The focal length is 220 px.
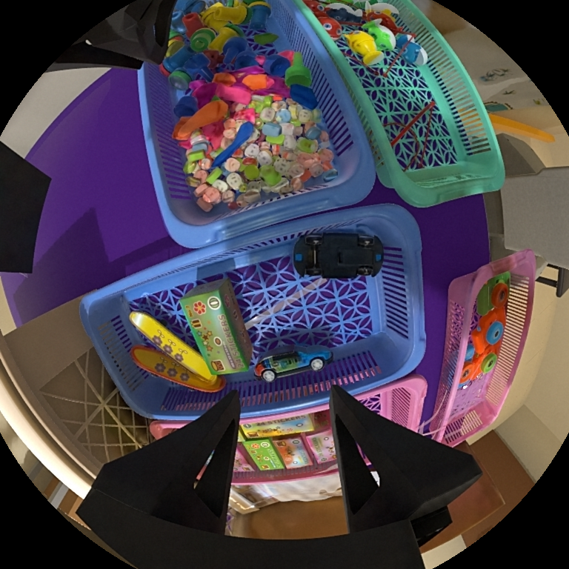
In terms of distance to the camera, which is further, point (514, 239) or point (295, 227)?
point (514, 239)

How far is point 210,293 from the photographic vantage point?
13.9 centimetres

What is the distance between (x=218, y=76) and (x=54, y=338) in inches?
9.90

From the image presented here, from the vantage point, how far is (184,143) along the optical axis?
0.439 feet

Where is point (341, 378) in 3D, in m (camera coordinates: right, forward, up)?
(0.046, 0.165, -0.076)

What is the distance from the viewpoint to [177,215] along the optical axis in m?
0.122

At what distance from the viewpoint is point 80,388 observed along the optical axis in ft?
0.408

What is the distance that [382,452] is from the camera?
0.041 meters

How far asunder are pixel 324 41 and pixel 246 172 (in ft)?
0.392

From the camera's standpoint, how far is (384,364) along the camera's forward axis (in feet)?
0.530

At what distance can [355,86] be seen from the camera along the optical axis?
0.095 meters

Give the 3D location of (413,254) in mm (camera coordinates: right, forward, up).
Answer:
(83, 125, 19)

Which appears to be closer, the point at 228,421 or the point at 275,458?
the point at 228,421

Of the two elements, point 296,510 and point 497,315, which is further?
point 296,510

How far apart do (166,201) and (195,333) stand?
0.301ft

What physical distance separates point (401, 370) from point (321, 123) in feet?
0.659

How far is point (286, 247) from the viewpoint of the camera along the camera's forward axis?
16.5cm
